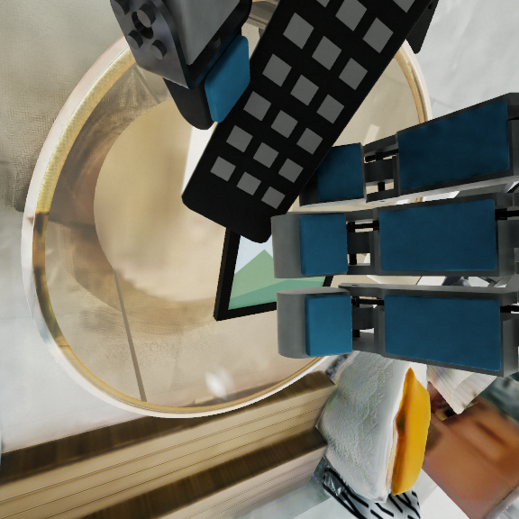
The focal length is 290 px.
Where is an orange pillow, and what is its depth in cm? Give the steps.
Position in the image: (408, 443)
Opposite edges: (400, 493), (419, 382)
Size in the image = sqrt((419 - 400)^2 + (493 - 382)^2) = 113 px
Actual size: about 51.0 cm
Depth = focal length * actual size / size in the image = 290 * 51.0 / 113 = 130.9 cm
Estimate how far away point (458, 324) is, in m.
0.094
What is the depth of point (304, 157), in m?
0.118
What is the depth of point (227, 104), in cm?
9.9
